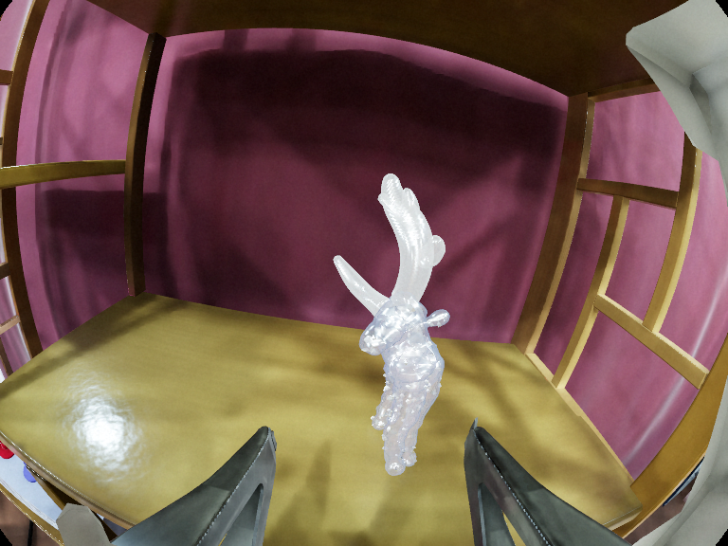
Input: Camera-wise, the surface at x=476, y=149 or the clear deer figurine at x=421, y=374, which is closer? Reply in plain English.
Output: That would be the clear deer figurine at x=421, y=374.
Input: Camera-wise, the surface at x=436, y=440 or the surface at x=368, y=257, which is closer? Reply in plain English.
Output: That would be the surface at x=436, y=440.
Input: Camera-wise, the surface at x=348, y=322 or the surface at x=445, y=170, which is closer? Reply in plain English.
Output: That would be the surface at x=445, y=170.
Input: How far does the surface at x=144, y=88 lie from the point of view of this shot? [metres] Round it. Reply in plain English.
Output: Its depth is about 0.21 m.
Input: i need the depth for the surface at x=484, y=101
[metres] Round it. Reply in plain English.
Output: Estimated at 0.28 m.
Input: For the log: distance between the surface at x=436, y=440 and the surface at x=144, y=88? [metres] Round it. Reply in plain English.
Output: My estimate is 0.40 m.
